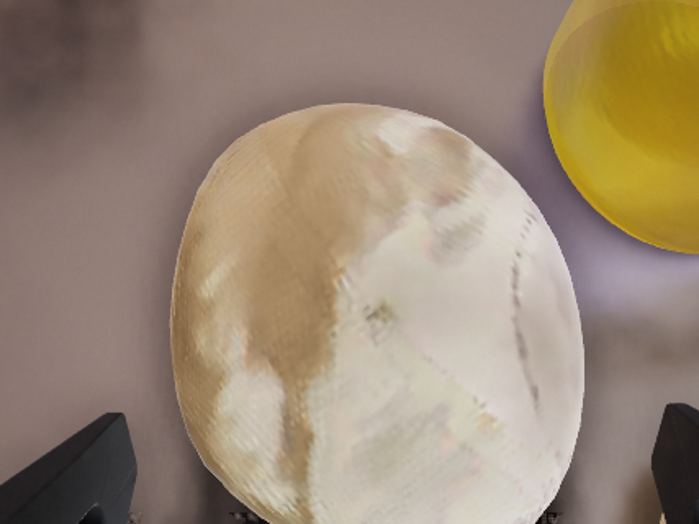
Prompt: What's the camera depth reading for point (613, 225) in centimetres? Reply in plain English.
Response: 15.9 centimetres or so.

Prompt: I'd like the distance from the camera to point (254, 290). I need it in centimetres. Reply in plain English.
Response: The depth is 12.4 centimetres.

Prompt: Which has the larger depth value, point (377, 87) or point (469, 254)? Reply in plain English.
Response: Point (377, 87) is more distant.

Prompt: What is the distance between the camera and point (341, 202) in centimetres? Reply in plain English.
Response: Estimated at 12.1 centimetres.

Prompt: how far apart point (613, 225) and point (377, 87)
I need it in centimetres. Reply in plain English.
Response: That's roughly 6.6 centimetres.

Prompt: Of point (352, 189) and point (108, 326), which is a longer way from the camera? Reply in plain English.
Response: Point (108, 326) is deeper.

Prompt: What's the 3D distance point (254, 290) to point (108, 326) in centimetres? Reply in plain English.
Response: Somewhere around 5.0 centimetres.

